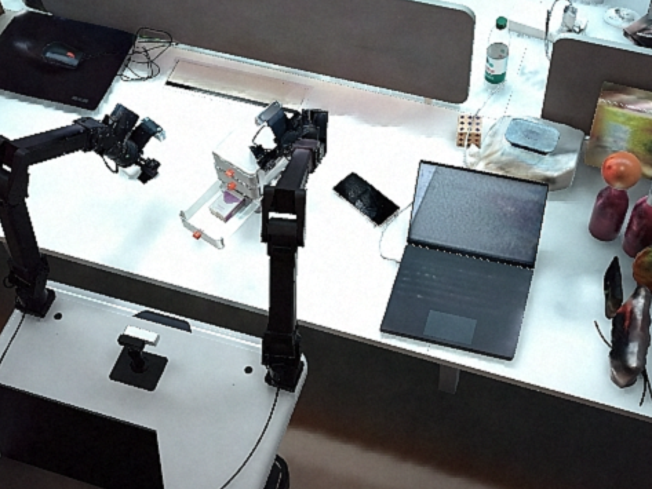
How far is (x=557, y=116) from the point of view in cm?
256.0

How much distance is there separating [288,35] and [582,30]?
2.582 feet

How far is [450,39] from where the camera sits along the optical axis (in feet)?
8.145

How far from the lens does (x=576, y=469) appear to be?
2907 millimetres

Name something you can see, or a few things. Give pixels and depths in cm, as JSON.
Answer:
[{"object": "mouse mat", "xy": [25, 48], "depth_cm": 285.0}, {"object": "laptop", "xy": [484, 323], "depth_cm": 231.2}]

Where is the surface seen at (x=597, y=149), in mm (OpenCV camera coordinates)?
(655, -229, 2498)

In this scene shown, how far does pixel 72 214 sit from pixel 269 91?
0.606 meters

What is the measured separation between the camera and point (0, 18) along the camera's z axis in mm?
2955

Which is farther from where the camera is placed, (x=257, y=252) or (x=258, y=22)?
(x=258, y=22)

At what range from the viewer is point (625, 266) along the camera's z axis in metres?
2.394

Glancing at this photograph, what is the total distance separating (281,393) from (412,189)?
2.034 feet

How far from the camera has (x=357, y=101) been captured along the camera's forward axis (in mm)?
2714

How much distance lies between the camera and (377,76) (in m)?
2.676

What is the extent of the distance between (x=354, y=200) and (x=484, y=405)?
2.813 ft

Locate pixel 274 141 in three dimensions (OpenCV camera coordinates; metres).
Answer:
(-0.115, -0.234, 2.355)

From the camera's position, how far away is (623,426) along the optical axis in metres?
2.969

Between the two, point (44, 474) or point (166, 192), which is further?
point (166, 192)

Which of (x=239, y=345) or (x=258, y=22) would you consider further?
(x=258, y=22)
